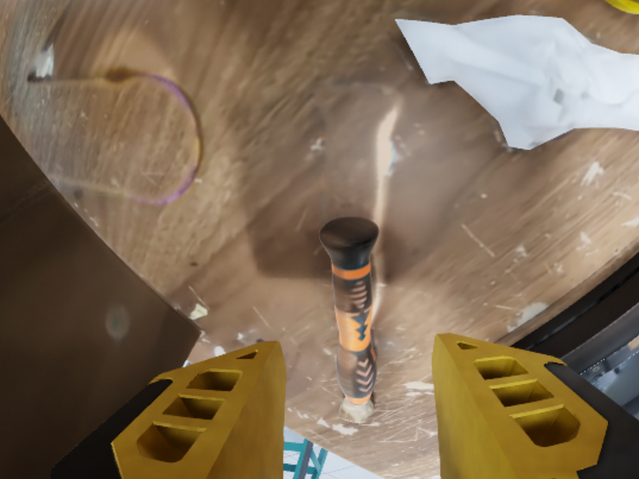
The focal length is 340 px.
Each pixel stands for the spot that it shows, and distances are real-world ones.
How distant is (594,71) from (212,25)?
12.9 centimetres

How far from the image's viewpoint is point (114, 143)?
12.7cm

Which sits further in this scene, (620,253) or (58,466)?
(620,253)

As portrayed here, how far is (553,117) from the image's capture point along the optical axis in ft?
0.28

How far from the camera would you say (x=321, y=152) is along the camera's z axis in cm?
11.4

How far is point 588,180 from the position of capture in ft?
0.31

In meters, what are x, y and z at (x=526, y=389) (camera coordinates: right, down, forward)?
(0.042, 0.030, 0.054)

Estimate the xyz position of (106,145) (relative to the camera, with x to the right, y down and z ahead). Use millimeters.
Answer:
(-97, -43, 128)

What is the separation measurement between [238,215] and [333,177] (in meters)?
0.04

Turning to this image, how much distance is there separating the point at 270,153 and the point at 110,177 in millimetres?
83

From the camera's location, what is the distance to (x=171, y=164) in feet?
0.42

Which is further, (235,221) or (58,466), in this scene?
(235,221)

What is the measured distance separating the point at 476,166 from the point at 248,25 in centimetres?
9.1

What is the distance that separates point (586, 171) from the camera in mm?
94

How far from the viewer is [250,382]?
0.218 ft

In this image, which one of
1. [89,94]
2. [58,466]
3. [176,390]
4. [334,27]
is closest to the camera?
[58,466]

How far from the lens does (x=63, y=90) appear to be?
11.9 centimetres
